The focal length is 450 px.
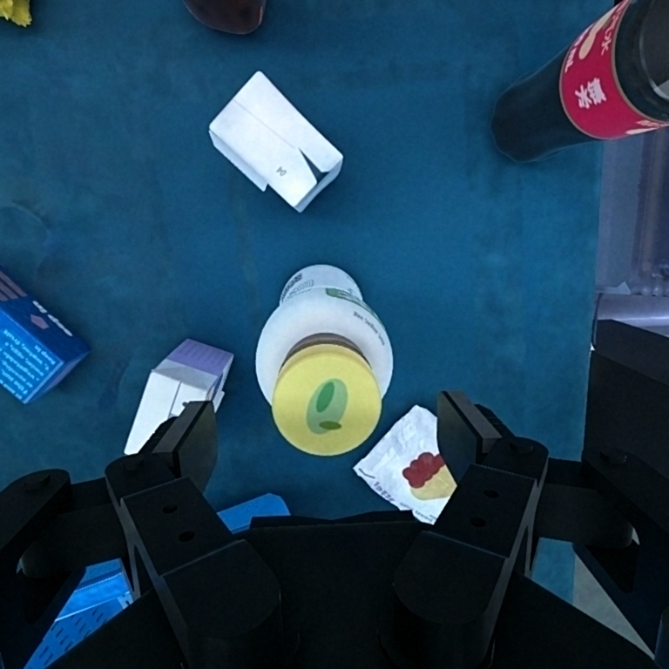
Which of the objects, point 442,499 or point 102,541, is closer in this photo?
point 102,541

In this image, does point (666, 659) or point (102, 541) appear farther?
point (102, 541)

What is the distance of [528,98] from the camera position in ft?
0.936

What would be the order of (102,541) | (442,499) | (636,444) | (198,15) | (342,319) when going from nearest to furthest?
(102,541) → (342,319) → (198,15) → (442,499) → (636,444)

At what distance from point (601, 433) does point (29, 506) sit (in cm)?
60.8

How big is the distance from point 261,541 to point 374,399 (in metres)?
0.091

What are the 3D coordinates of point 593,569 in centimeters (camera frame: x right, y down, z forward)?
(5.7, 5.1, 9.9)

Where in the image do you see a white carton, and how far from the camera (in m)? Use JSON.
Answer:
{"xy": [267, 119], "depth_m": 0.246}

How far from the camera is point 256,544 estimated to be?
3.09 inches

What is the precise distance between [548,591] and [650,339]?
67.5cm

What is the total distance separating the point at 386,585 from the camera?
0.069 meters

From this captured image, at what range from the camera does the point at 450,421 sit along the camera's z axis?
0.448 feet

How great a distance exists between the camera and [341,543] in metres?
0.078

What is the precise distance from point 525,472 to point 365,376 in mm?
74

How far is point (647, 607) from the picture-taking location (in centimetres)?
8.2

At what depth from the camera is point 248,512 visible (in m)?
0.378

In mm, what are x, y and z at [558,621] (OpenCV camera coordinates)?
(31, 39, 62)

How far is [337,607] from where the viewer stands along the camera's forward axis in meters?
0.065
